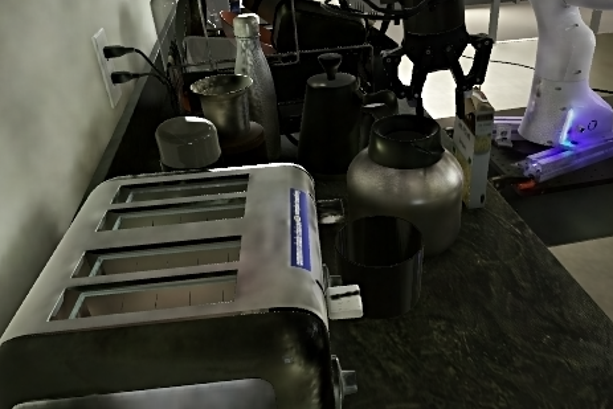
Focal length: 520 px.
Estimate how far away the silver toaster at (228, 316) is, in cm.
38.7
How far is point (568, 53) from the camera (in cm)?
104.1
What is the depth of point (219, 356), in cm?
35.7
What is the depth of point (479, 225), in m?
0.782
